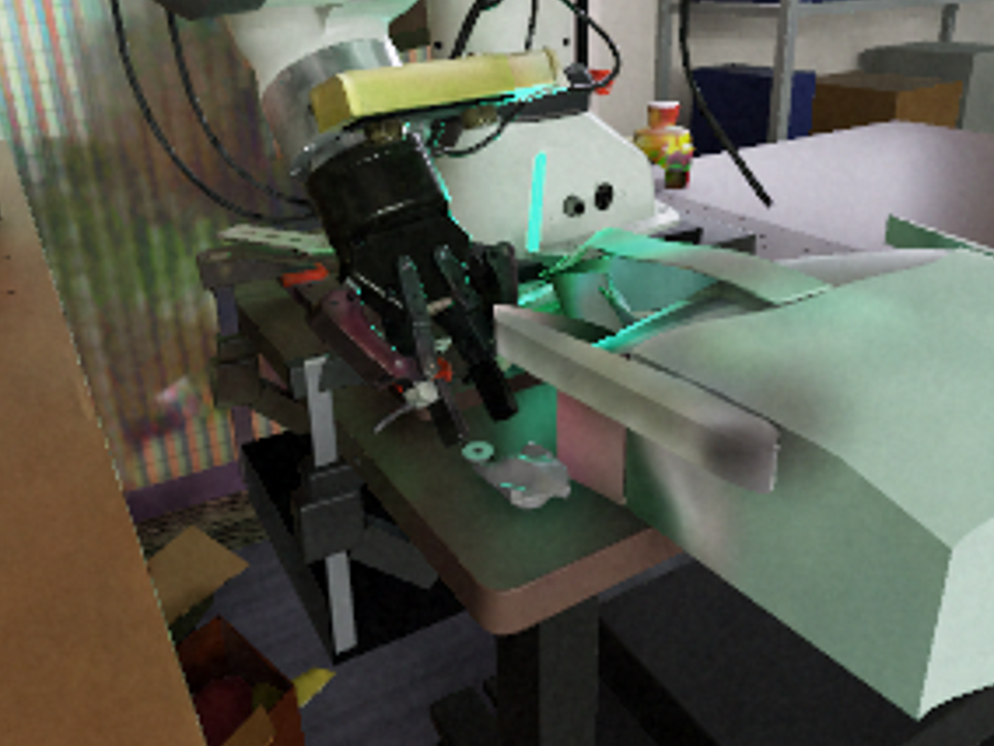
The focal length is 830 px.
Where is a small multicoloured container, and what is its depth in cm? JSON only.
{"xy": [656, 138], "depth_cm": 99.0}
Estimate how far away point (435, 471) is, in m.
0.459
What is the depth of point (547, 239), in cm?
64.1
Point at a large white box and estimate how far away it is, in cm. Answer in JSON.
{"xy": [971, 474], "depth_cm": 29.3}
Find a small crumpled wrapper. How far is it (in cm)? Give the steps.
Position in the image: (526, 471)
Edges: (495, 490), (562, 463)
Size in pixels = sqrt((562 - 495)^2 + (490 - 463)^2) = 72 px
True size ≈ 3.9 cm
Depth = focal length * true size / size in pixels = 830 * 3.9 / 72 = 45.0 cm
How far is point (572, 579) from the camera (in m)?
0.387
